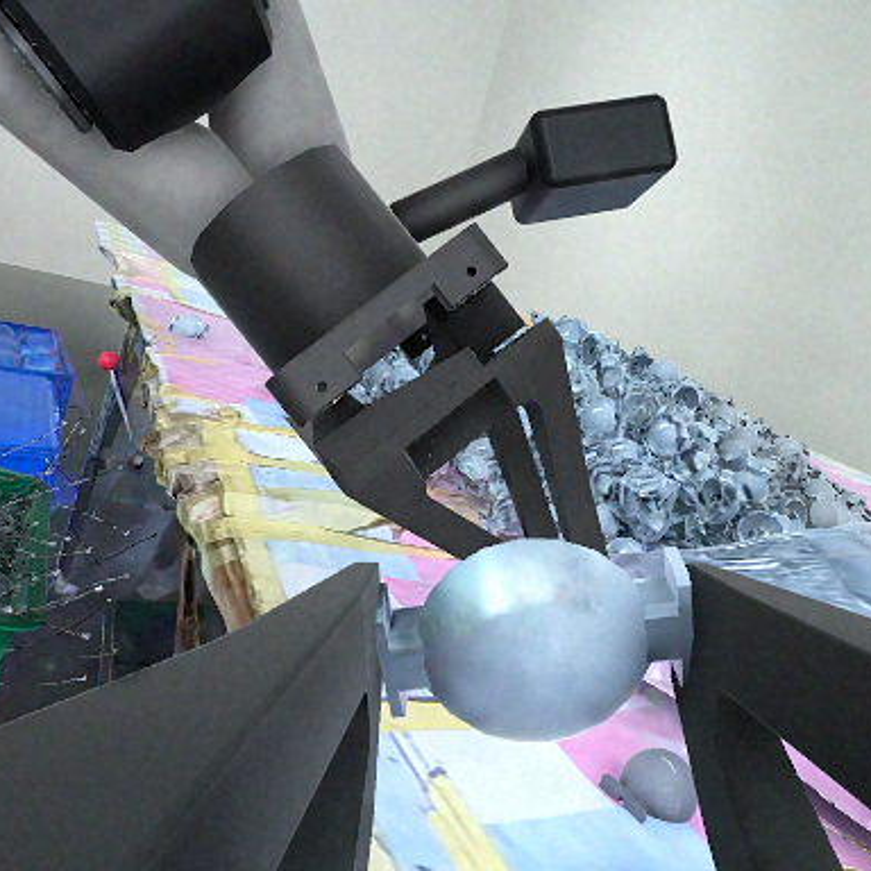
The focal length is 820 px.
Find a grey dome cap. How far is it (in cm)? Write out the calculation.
Location: (674, 792)
Opposite edges: (648, 748), (648, 815)
Apparent span = 815 − 748 = 67 px
Physical span ≈ 1.9 cm
Distance from the camera = focal length × physical span ÷ apparent span = 820 × 1.9 ÷ 67 = 23.3 cm
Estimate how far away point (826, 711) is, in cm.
5.5
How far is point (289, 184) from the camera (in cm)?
21.3
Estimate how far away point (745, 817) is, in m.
0.071
